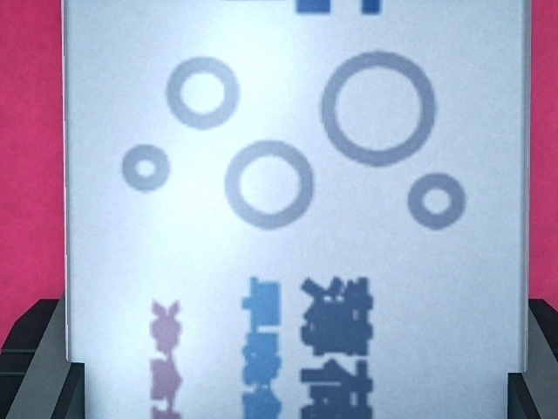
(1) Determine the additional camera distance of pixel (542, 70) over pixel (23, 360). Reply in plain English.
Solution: Something like 3.4 cm.
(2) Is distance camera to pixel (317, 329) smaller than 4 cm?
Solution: No
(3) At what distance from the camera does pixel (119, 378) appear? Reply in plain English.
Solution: Around 7.9 cm.
